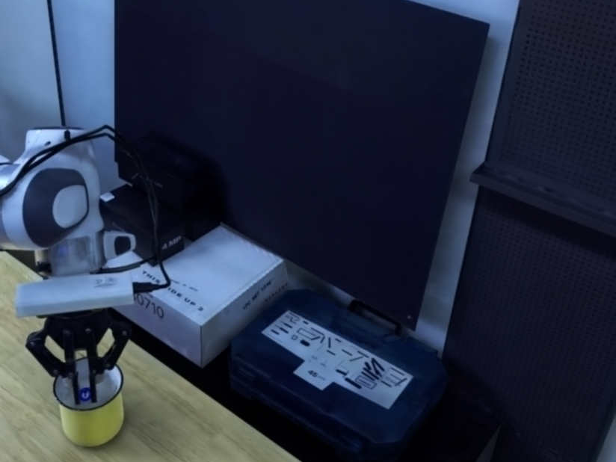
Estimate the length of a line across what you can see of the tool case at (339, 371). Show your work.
Real size ≈ 38.3 cm
Edge pixels: (256, 317), (423, 425)
Size in pixels = sqrt((423 - 256)^2 + (425 - 317)^2) = 199 px
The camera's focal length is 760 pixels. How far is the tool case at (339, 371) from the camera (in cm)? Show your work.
Distance from the camera = focal length * real size / size in pixels = 760 * 38.3 / 199 = 146.3 cm
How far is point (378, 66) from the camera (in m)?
1.32
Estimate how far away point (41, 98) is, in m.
2.18
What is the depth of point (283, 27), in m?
1.43
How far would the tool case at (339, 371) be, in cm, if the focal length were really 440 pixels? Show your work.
Distance from the camera = focal length * real size / size in pixels = 440 * 38.3 / 199 = 84.7 cm
